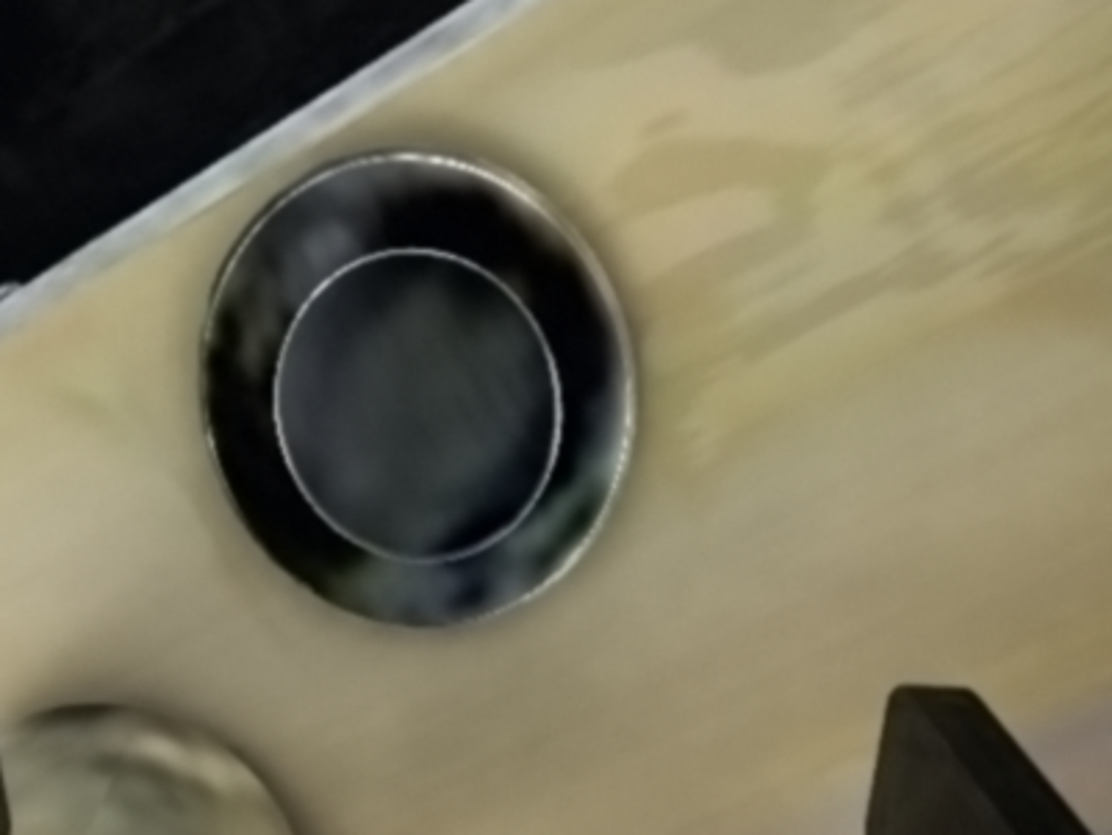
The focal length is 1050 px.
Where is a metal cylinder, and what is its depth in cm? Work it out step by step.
Location: (417, 484)
Endpoints: (415, 144), (415, 629)
Size in the image = 629 - 144 = 485 px
Actual size ≈ 9.4 cm
Depth = focal length * actual size / size in the image = 1050 * 9.4 / 485 = 20.4 cm
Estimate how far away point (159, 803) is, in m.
0.209
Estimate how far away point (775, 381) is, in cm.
20.5
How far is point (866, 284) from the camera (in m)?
0.198
